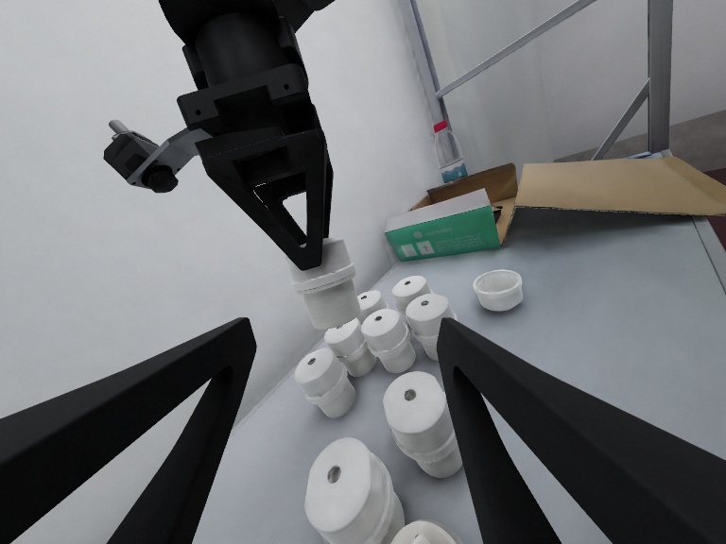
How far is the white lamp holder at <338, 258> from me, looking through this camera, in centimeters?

~16.7 cm

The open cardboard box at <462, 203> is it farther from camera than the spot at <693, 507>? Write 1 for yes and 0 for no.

1

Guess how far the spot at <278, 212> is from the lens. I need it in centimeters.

~19.9 cm

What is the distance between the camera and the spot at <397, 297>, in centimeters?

~29.1 cm

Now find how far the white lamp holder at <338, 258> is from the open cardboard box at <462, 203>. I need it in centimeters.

~30.4 cm

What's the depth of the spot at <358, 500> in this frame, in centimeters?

~12.6 cm

